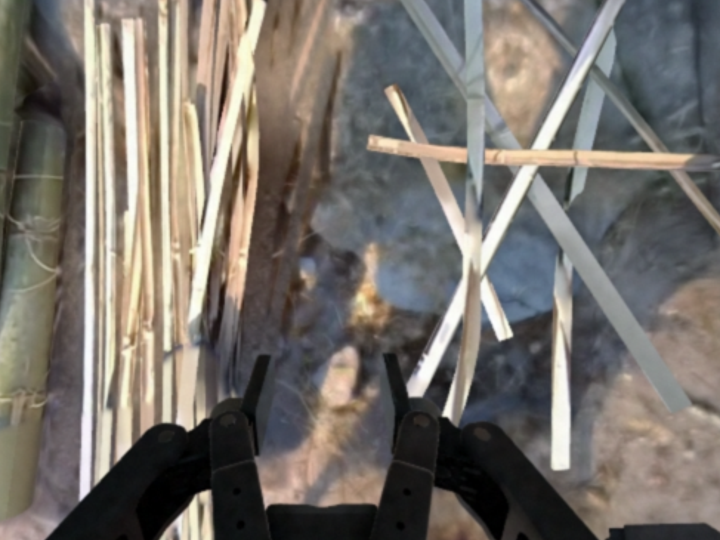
How much distance separates the camera from the split bamboo strip at (692, 164)?
A: 90.1 cm B: 157.4 cm C: 51.5 cm
C
what depth is pixel (101, 48) at
A: 28.7 cm B: 59.0 cm
B
In the actual world, pixel (581, 139) is how far from the split bamboo strip at (692, 164)?
A: 20.4 cm B: 13.7 cm
B
How far is pixel (315, 530) from where the picture was taken?
A: 5.7 cm B: 9.0 cm C: 14.2 cm D: 22.3 cm
B
120 cm — is the pale strip at (475, 62) closer than that to the camera?
A: Yes B: No
A
